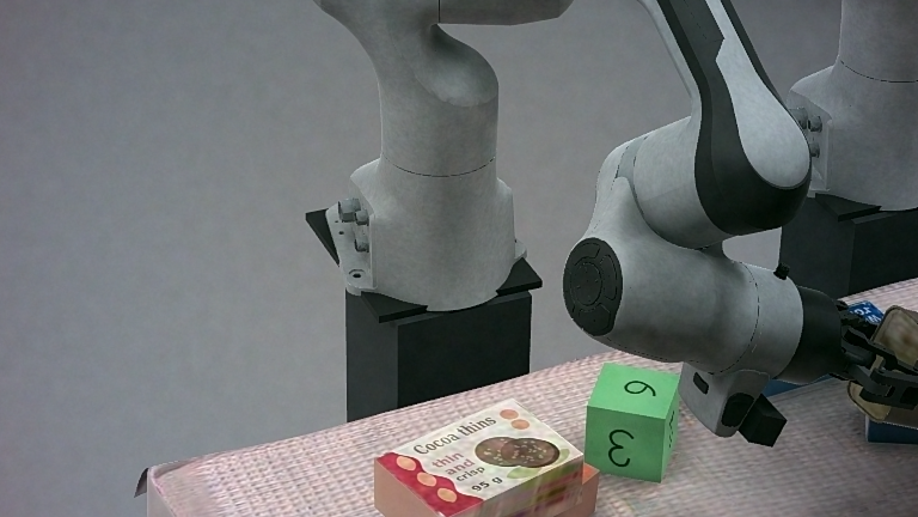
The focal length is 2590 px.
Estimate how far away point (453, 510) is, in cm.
206.3
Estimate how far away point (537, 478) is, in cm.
210.4
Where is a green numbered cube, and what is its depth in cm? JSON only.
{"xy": [640, 450], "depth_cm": 224.1}
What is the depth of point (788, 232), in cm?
277.0
